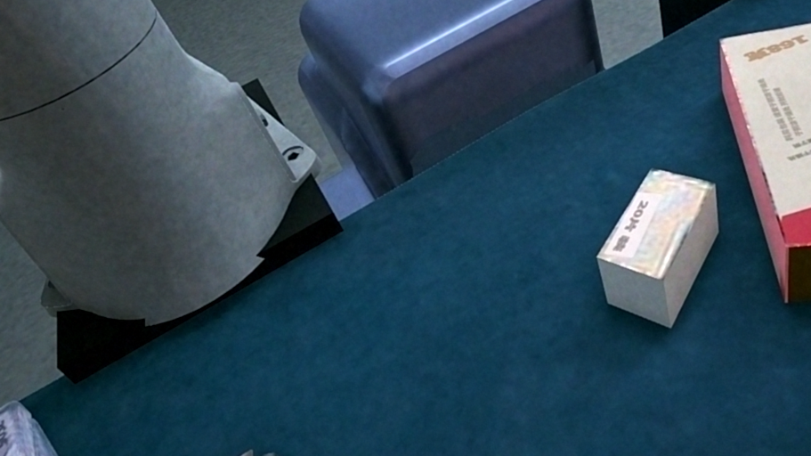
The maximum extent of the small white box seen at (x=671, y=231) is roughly 7.0 cm.
